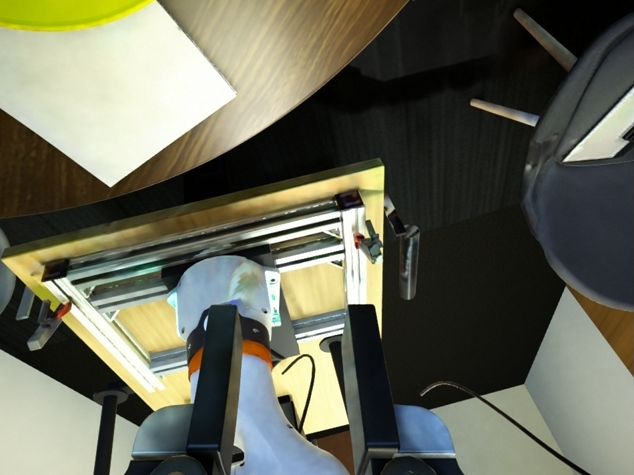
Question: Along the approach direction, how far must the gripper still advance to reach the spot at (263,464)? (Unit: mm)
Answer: 85 millimeters

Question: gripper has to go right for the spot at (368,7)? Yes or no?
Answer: yes

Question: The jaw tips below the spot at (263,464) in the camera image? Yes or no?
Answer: no

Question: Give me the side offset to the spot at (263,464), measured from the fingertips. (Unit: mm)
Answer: left: 32 millimeters

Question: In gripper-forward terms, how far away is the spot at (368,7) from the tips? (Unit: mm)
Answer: 221 millimeters

